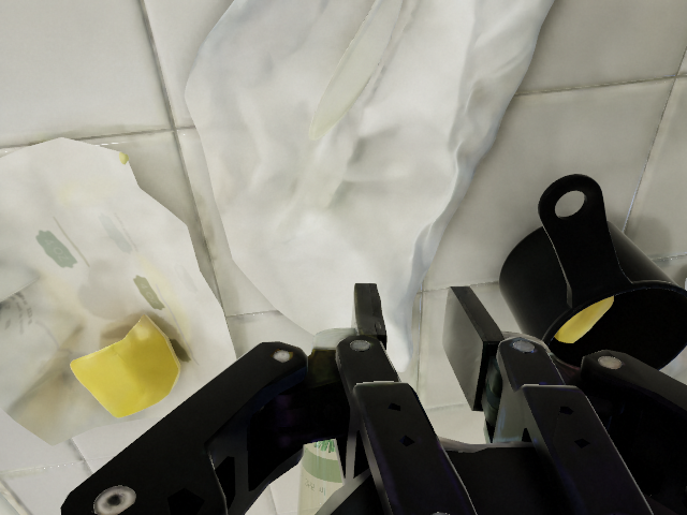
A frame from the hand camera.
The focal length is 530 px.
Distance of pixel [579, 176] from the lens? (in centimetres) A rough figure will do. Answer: Maybe 19 centimetres.
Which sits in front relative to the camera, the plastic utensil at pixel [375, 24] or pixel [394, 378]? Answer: The closer one is pixel [394, 378].
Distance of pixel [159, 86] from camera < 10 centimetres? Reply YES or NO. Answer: NO.
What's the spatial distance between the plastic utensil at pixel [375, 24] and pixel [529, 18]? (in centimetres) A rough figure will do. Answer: About 6 centimetres apart.
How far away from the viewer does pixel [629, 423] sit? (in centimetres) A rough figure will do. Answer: It's 13 centimetres away.
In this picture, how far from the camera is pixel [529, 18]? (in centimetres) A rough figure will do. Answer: The camera is 20 centimetres from pixel [529, 18].
